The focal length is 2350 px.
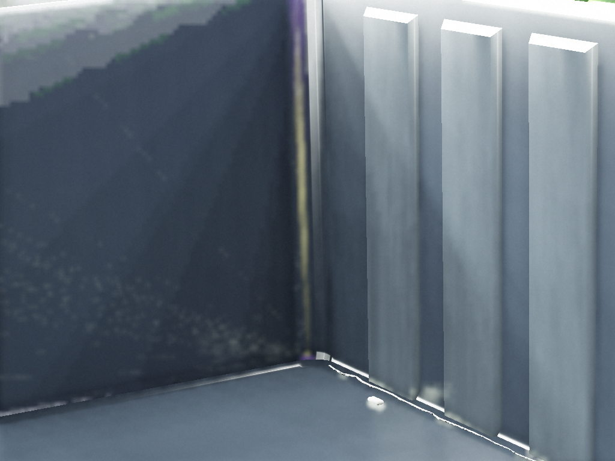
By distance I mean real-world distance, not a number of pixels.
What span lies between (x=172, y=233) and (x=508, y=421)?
8.4 cm

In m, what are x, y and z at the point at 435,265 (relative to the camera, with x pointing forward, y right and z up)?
(0.431, 0.024, -0.006)

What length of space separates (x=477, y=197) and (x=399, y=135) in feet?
0.10

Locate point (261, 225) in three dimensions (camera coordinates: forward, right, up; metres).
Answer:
(0.468, -0.009, 0.001)

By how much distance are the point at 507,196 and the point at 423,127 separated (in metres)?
0.03

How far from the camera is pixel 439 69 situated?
1.387 feet

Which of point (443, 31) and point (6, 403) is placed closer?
point (443, 31)

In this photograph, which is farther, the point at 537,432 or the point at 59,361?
the point at 59,361

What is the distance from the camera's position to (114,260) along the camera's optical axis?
17.89 inches

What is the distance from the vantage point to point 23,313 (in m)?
0.45

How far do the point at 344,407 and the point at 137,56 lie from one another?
78 millimetres

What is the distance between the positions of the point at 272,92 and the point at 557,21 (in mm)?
92

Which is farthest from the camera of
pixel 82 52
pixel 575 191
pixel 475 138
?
pixel 82 52

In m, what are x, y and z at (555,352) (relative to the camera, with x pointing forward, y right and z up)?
(0.395, 0.042, -0.021)

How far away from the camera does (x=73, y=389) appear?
454 mm

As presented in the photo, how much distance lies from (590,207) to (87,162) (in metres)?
0.11

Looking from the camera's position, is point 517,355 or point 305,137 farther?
point 305,137

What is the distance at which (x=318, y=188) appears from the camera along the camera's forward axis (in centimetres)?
46.9

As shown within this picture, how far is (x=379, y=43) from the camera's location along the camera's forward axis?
1.441 ft

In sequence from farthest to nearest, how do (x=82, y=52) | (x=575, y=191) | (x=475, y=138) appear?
1. (x=82, y=52)
2. (x=475, y=138)
3. (x=575, y=191)

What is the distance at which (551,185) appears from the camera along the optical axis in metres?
0.39

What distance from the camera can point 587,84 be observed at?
1.240 ft

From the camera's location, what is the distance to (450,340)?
427 mm
